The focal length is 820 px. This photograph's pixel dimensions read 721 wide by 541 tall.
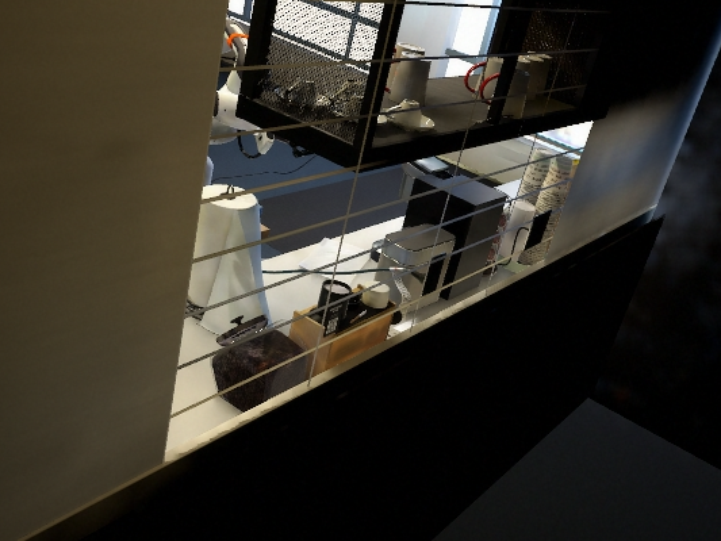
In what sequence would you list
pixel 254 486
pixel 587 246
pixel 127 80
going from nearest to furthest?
pixel 127 80 < pixel 254 486 < pixel 587 246

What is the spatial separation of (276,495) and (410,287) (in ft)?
2.681

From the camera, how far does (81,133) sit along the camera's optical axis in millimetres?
1039

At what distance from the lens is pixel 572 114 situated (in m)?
2.348

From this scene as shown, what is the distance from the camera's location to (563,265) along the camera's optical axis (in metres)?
2.871

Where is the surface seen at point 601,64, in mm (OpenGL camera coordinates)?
(695, 596, -2356)

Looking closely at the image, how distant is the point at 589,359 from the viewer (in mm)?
3583

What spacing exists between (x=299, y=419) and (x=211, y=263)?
560 millimetres

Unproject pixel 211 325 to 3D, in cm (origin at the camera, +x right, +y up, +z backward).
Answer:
(-38.0, -14.0, -210.8)

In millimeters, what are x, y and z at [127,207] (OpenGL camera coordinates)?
(-325, 88, -1154)

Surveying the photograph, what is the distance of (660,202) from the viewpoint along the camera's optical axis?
11.687ft

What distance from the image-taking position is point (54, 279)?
3.631ft

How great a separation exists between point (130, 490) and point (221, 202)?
81.5 cm

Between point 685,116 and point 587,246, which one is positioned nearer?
point 587,246

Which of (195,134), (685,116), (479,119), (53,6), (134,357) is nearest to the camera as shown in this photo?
(53,6)

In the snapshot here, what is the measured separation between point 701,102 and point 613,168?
780 mm

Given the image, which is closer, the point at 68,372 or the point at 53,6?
the point at 53,6

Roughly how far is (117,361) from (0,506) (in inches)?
10.29

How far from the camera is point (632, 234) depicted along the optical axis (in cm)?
323.8

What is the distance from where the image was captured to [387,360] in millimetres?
2038

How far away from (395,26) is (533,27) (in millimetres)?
1086

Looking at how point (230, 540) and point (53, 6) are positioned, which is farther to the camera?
point (230, 540)

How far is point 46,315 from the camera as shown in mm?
1123
